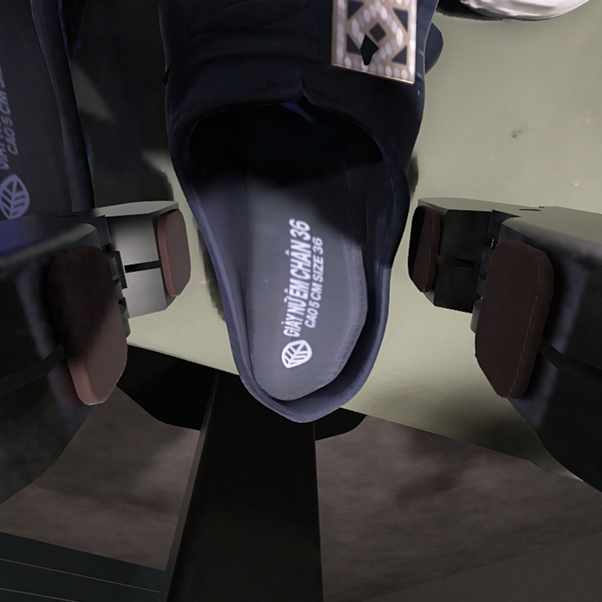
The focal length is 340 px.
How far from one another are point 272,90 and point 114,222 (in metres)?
0.061

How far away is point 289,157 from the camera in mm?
138

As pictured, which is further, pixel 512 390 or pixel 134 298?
pixel 134 298

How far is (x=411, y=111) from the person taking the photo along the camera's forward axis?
0.104m

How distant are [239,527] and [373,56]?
37.8 cm

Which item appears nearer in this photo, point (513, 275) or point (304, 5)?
point (513, 275)

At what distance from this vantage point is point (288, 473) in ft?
1.263

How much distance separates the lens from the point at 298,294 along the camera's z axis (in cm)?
14.6

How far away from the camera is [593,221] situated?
70 millimetres

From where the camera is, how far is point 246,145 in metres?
0.139

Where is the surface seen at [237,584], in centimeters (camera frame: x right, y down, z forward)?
(-5.5, 24.6, 29.1)

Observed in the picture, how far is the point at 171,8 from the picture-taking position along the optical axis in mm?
99

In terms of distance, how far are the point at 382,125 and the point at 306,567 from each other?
1.240 feet

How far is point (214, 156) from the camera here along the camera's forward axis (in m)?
0.131

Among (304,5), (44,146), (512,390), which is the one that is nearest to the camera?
(512,390)

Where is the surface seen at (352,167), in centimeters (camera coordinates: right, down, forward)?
(2.1, -5.4, 13.6)

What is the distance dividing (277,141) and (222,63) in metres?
0.041
